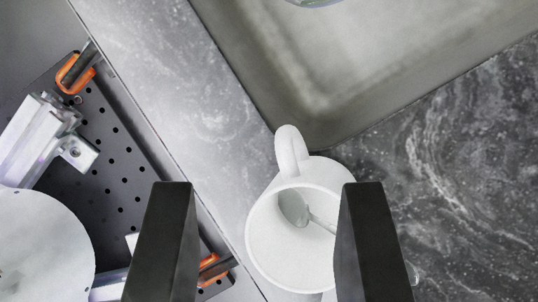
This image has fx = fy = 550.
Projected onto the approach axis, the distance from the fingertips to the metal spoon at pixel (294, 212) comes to 242 millimeters.
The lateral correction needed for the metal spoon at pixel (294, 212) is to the right.
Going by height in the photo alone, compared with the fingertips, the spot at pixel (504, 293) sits lower.
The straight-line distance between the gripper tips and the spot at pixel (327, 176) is 271 millimeters.
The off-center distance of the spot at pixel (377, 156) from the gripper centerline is 87 millimeters to the right.
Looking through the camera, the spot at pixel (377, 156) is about 429 millimeters away.
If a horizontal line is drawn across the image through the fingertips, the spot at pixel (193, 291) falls below it.
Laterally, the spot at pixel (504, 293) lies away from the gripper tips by 190 millimeters to the right.
